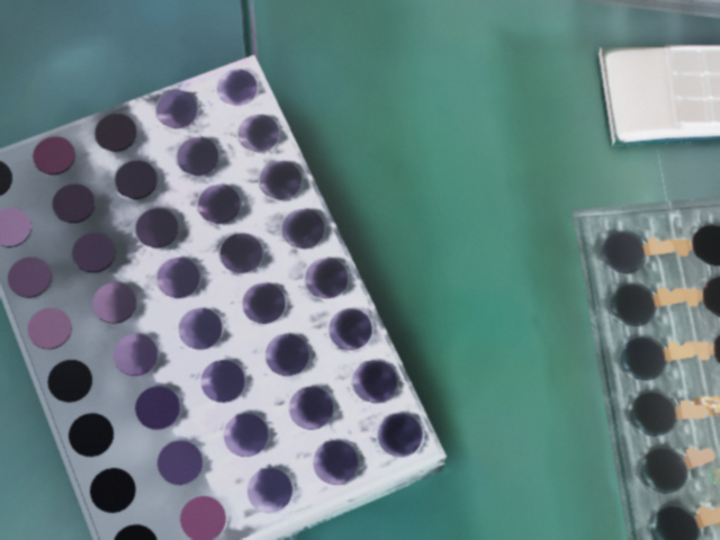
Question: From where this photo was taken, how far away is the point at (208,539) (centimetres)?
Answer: 132

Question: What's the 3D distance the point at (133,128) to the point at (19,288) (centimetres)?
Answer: 19

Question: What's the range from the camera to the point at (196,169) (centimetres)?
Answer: 146

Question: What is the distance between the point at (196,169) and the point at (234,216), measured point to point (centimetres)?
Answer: 6

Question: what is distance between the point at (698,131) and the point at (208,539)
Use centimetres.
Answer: 63

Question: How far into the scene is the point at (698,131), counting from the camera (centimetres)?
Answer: 153

